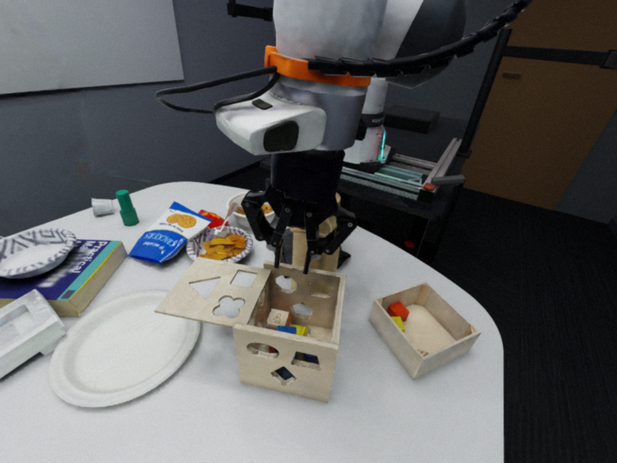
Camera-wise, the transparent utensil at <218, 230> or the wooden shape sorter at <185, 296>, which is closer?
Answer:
the wooden shape sorter
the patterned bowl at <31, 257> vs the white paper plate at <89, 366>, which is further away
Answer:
the patterned bowl
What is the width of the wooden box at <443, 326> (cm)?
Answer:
14.4 cm
